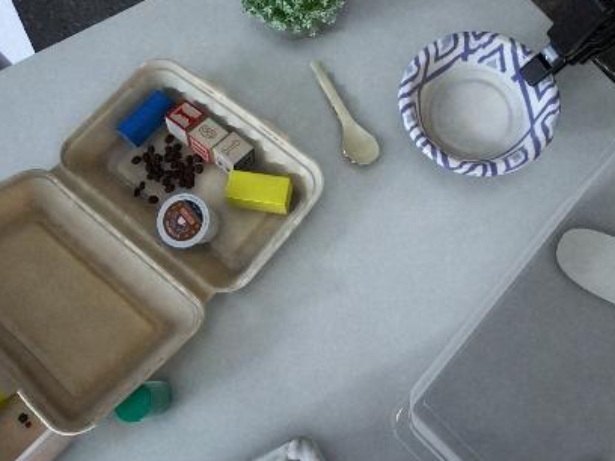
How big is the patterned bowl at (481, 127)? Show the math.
Actual size ~ 15.0 cm
Edge pixels: (399, 103), (560, 103)
Apparent size = 560 - 399 = 161 px
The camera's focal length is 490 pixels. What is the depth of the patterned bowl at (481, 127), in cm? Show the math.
Distance = focal length * actual size / apparent size = 490 * 15.0 / 161 = 45.7 cm
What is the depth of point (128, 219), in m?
0.47
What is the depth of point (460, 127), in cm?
49.6
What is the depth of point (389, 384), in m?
0.46
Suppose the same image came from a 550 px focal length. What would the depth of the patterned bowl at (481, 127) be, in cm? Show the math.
Distance = focal length * actual size / apparent size = 550 * 15.0 / 161 = 51.2 cm
